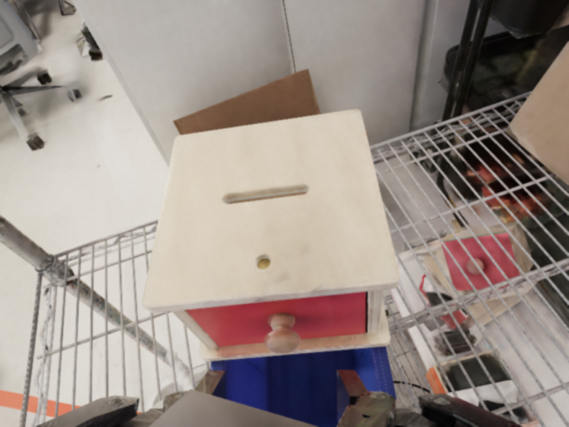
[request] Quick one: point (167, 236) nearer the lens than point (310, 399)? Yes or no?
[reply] Yes.
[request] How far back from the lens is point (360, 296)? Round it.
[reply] About 24 cm.
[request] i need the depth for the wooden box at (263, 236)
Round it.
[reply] About 24 cm.
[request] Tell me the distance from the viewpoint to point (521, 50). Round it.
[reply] About 108 cm.
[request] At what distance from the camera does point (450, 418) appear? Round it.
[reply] About 11 cm.
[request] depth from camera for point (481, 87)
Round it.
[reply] About 102 cm.
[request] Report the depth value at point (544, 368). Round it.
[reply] About 76 cm.
